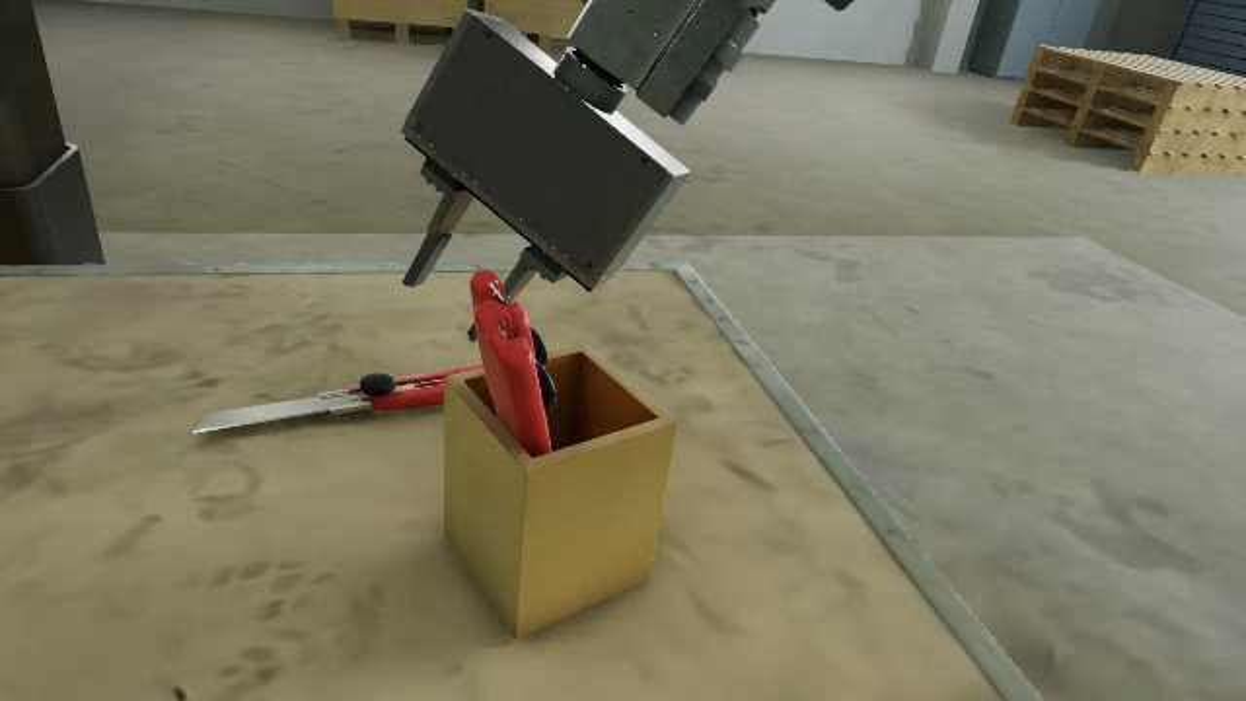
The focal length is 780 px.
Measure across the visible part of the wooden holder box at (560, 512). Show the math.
Actual size: about 13.1 cm
Endpoints: (560, 349), (560, 618)
Size in pixels = 618 - 349 = 269 px
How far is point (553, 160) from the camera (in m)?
0.444
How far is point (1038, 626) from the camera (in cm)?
140.3
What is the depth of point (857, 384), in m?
2.089
